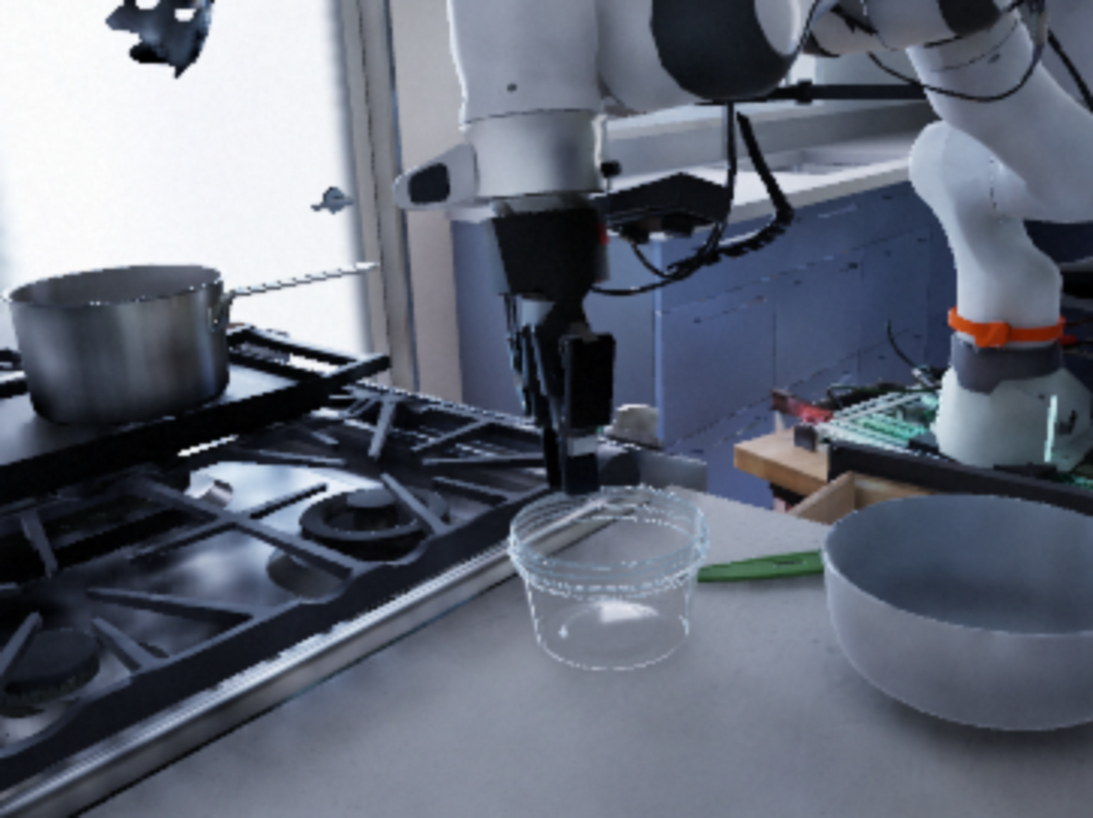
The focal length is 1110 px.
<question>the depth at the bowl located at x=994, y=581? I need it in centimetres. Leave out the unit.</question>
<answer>67.7</answer>
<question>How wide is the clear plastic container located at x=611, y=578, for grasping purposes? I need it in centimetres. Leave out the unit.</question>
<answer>9.9</answer>
